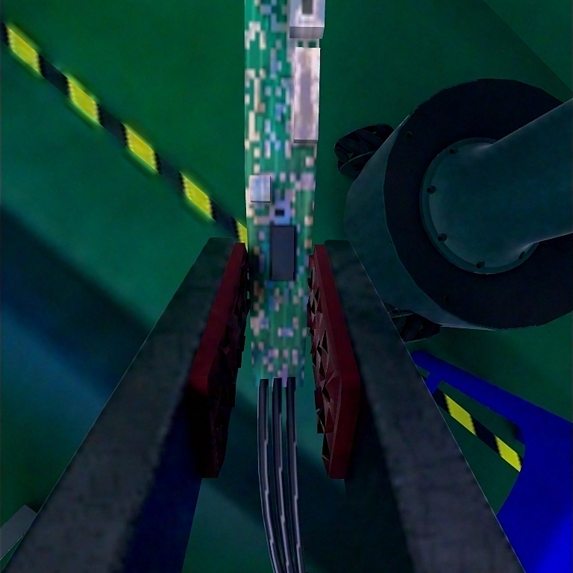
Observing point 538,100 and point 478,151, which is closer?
point 478,151

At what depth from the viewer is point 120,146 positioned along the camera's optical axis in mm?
814

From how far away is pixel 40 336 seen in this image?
2.496 feet

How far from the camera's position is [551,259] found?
66.0 cm

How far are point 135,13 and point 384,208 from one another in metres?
0.775

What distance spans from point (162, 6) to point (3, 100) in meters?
0.428

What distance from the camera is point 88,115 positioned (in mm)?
807

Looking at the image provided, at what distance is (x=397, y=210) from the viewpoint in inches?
24.24

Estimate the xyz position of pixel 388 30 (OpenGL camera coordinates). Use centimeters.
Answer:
(27.4, 69.0, -94.6)

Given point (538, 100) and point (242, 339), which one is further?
point (538, 100)

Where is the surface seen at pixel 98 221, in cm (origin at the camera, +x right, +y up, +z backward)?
(-42.6, 14.6, -79.5)

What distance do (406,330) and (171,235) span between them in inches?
22.31

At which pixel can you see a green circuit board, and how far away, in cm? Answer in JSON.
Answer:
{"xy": [289, 195], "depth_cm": 7.3}

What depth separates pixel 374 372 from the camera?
0.121 feet

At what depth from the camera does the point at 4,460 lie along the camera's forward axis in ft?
2.410

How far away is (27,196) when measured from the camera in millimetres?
775

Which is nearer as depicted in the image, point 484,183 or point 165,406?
point 165,406

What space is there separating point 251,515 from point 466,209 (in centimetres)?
78.6
